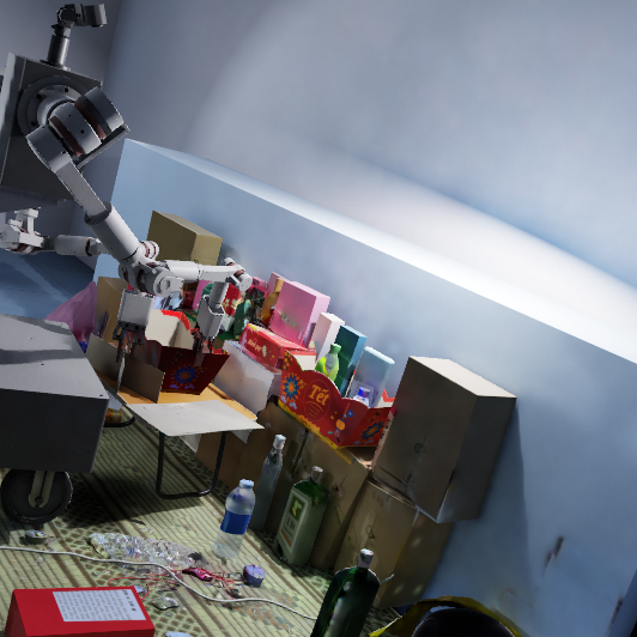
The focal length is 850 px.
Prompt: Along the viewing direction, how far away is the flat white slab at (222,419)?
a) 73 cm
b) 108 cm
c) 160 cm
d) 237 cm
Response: d)

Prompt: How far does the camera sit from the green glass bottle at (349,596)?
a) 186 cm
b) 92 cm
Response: a)

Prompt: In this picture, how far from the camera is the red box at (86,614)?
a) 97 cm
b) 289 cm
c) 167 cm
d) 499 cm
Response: c)

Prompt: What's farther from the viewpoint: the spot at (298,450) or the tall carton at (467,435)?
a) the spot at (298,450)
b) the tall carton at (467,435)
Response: a)

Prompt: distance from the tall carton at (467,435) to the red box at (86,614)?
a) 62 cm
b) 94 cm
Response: b)

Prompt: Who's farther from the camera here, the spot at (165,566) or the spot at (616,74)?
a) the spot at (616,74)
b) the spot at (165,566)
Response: a)

